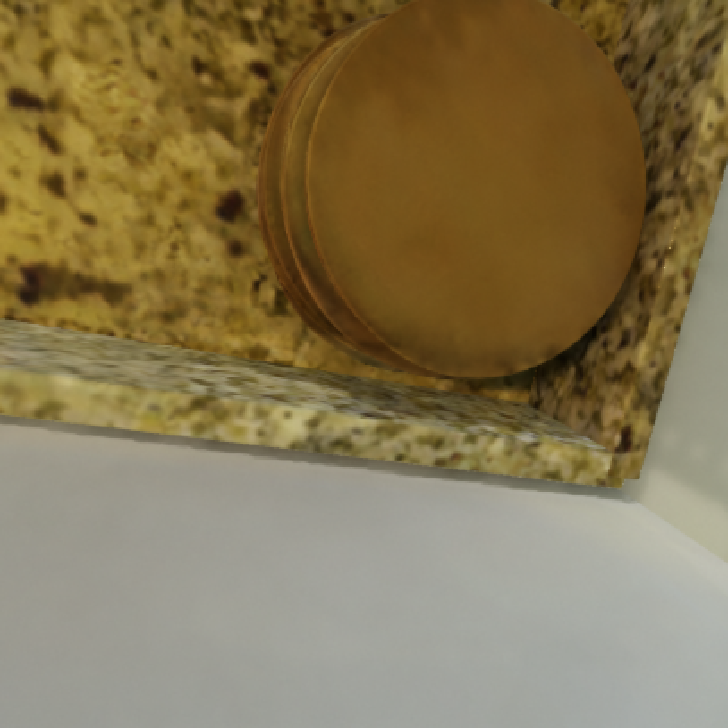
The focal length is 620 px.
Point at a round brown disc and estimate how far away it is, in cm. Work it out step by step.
Pixel: (512, 172)
Edge pixels: (349, 53), (606, 310)
Apparent size = √((606 − 349)² + (310 − 53)²) = 363 px
Physical size ≈ 17.5 cm
Distance = focal length × physical size ÷ apparent size = 620 × 17.5 ÷ 363 = 29.9 cm
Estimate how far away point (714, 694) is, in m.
0.17
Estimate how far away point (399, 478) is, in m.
0.28
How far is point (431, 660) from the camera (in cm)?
15.6
